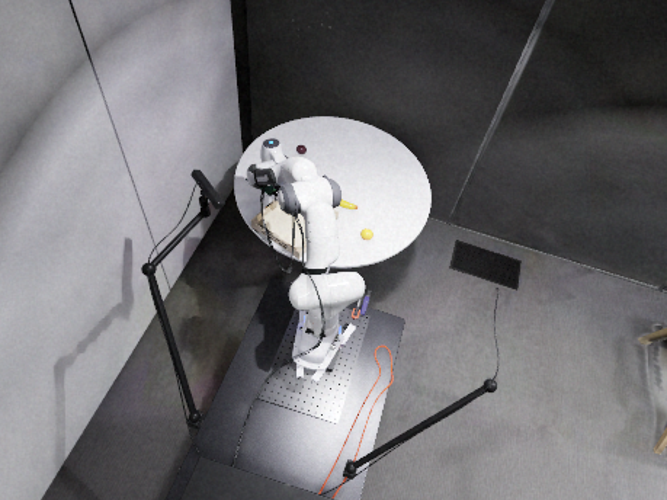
Seen from the camera, the surface at (587, 188) lies at a depth of 2.8 m.
Measured from the camera, the surface at (223, 180) sits behind the surface at (400, 53) by 0.7 m.
Seen from the camera, the surface at (273, 143) lies at a depth of 2.0 m.
Comparing the surface at (432, 271) with the surface at (183, 23), the object at greater depth is the surface at (432, 271).
The camera is separated from the surface at (538, 448) by 2.6 m.
Measured in 3D, the distance from the surface at (587, 188) to the surface at (400, 53) is 1.4 m.
